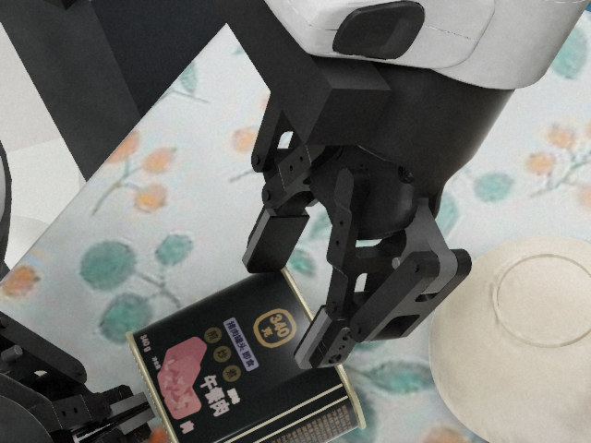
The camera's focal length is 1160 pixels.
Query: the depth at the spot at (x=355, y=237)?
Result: 48.5 cm
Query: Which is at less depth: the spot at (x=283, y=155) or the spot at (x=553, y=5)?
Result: the spot at (x=553, y=5)
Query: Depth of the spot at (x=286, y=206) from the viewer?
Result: 54.4 cm
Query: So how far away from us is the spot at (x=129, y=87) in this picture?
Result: 87.7 cm
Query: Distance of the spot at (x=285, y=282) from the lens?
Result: 57.7 cm
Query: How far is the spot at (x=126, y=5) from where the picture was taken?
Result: 83.4 cm
